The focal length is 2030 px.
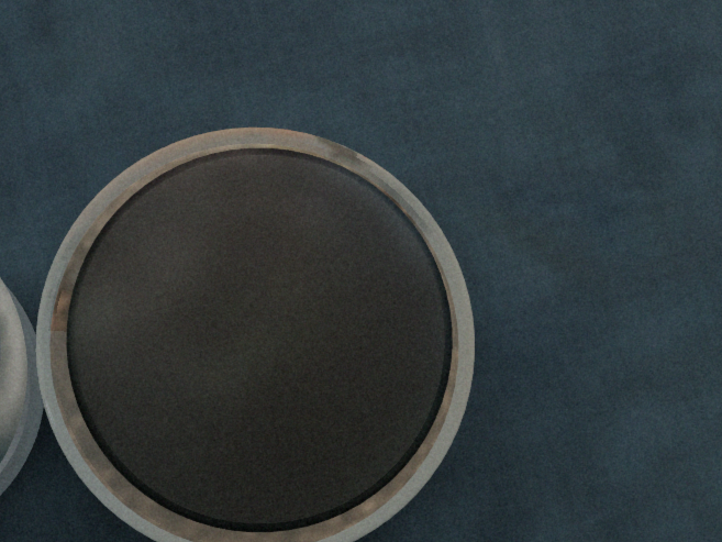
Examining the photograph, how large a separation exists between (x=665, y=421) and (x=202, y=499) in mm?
133

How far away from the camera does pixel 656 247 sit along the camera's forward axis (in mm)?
440

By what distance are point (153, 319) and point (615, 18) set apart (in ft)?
0.496

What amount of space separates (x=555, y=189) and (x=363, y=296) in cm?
10.5

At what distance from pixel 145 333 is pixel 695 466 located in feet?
0.477

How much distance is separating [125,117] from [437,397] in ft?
0.403

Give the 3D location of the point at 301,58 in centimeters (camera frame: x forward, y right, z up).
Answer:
(44.0, -1.3, 4.6)

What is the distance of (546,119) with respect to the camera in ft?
1.451

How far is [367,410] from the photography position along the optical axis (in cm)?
34.4

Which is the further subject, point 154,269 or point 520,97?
point 520,97

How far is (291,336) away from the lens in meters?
0.345

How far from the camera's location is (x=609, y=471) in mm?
434

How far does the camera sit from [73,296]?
0.344m

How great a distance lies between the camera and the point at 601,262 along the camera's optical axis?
0.439m

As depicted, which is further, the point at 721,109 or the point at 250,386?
the point at 721,109

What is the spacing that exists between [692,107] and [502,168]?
0.146 ft

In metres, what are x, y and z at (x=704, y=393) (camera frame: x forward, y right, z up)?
(0.437, 0.074, -0.026)

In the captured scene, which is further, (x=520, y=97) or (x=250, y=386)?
(x=520, y=97)

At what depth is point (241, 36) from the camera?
440mm

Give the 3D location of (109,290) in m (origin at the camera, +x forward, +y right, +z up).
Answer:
(0.344, -0.043, -0.003)

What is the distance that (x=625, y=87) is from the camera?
0.444 metres
